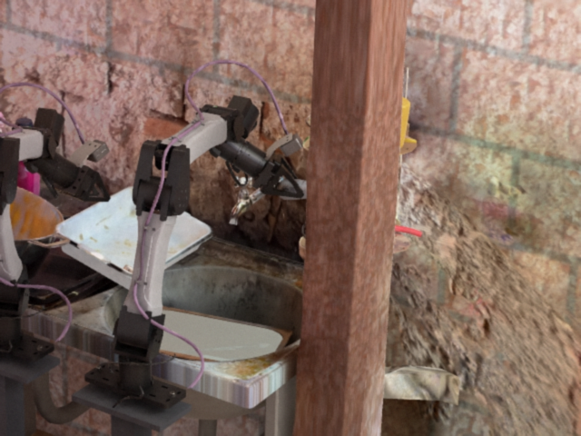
<question>How far is pixel (511, 310) from me, looking through this camera in meters?</question>
<answer>3.96m</answer>
<question>Where along the depth axis is pixel (466, 360), counting from the camera in meters?</question>
<answer>4.06m</answer>
<question>At what distance from the camera does pixel (469, 75) appear in meters?</question>
<answer>3.82m</answer>
<question>Under 6m from the camera, pixel (304, 405)? Return a boolean.</question>
<answer>true</answer>
